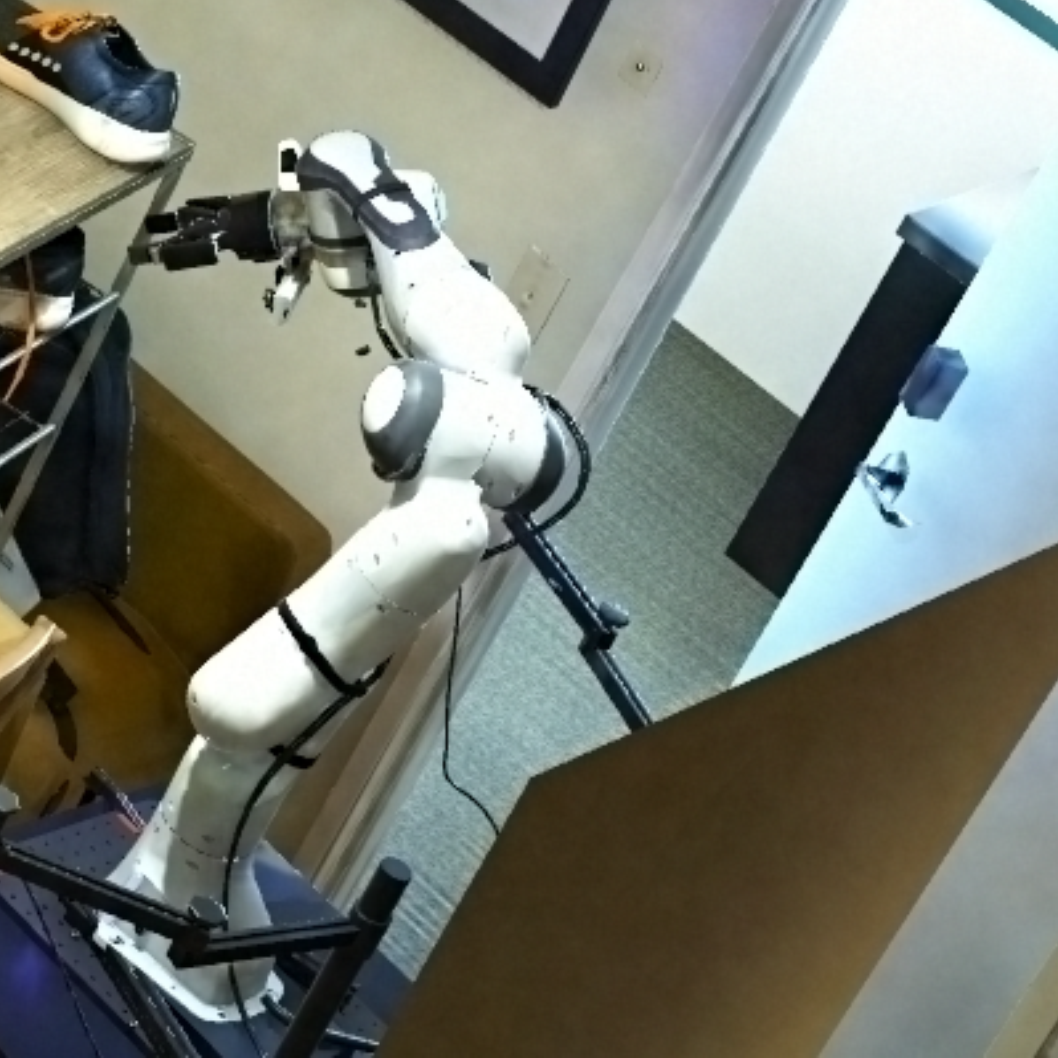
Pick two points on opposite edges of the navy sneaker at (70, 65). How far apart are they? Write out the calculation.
Actual size ≈ 12.6 cm
Edge pixels: (41, 105), (108, 16)
Apparent size = √((108 - 41)² + (105 - 16)²) = 111 px
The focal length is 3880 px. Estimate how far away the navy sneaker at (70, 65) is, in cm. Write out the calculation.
Distance from the camera = focal length × actual size / apparent size = 3880 × 12.6 / 111 = 440.4 cm
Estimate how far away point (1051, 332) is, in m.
5.21
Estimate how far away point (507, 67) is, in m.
4.99
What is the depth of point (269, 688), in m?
3.83
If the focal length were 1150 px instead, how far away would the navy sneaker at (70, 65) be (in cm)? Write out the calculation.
Distance from the camera = focal length × actual size / apparent size = 1150 × 12.6 / 111 = 130.5 cm
